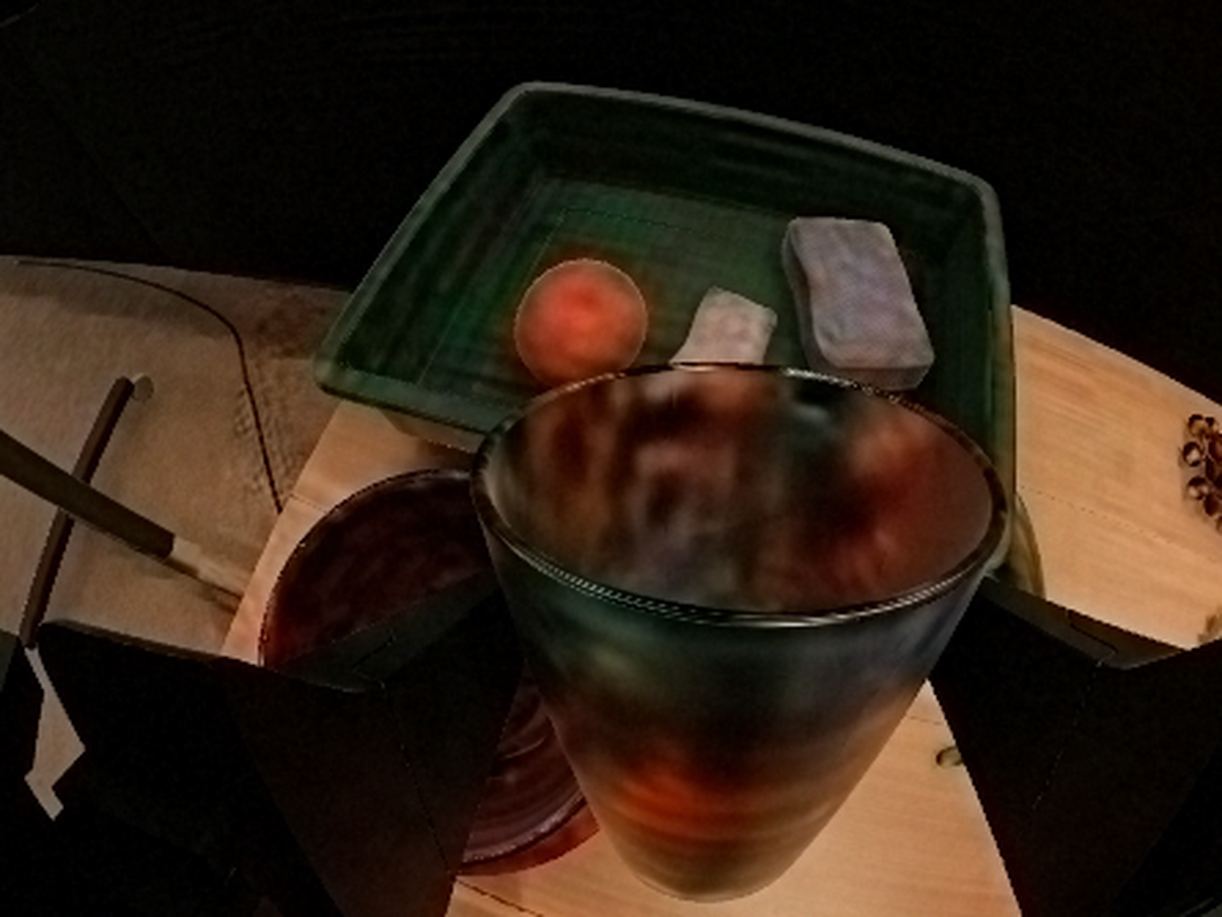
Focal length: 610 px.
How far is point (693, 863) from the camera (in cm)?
9.0
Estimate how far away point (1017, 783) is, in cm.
6.7
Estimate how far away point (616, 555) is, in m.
0.123
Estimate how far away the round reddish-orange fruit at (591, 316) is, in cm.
30.3
